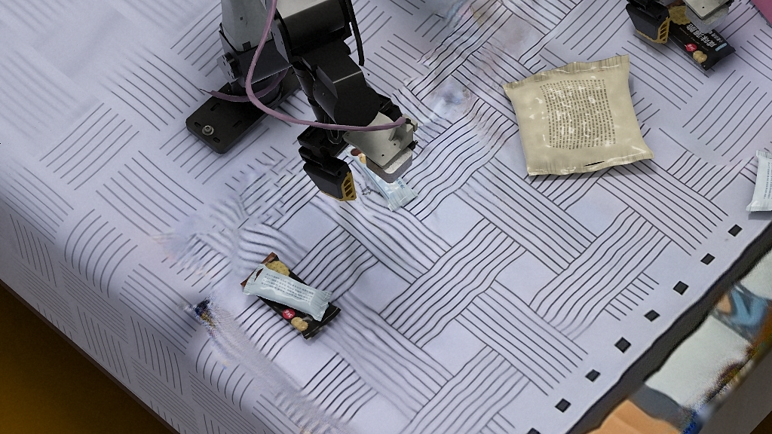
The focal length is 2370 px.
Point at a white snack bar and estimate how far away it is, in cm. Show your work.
Position in the image: (301, 300)
Edge pixels: (249, 277), (326, 306)
Apparent span = sqrt((326 - 249)^2 + (306 - 277)^2) = 82 px
True span: about 10.3 cm
Distance from the camera = focal length * true span / apparent span = 2370 * 10.3 / 82 = 297.7 cm
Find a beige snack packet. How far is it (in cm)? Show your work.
Position in the image: (552, 109)
Edge pixels: (519, 133), (632, 105)
Apparent span = sqrt((632 - 519)^2 + (133 - 105)^2) = 116 px
True span: about 14.9 cm
Distance from the camera = focal length * true span / apparent span = 2370 * 14.9 / 116 = 304.4 cm
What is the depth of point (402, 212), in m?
2.987
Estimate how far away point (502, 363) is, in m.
2.869
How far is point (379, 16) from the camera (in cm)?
314.5
